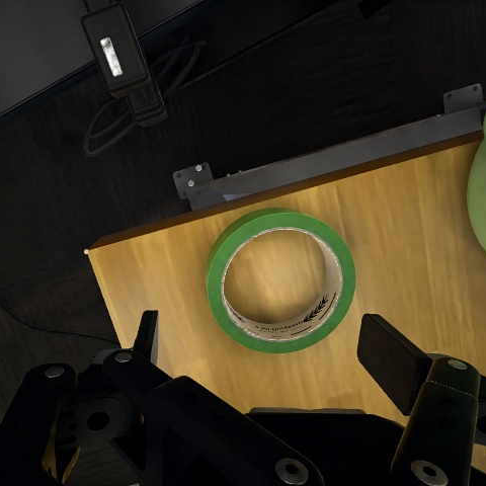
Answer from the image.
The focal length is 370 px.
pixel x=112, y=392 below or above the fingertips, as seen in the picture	below
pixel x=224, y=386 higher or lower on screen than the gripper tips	lower
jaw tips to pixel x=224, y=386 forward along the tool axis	9.7 centimetres
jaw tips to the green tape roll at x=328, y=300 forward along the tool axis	8.3 centimetres
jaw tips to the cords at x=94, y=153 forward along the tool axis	16.4 centimetres
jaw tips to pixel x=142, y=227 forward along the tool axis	13.1 centimetres
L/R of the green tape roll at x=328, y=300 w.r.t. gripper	right
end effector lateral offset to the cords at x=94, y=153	left by 10.7 centimetres
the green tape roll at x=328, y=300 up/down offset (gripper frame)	down by 2.6 centimetres
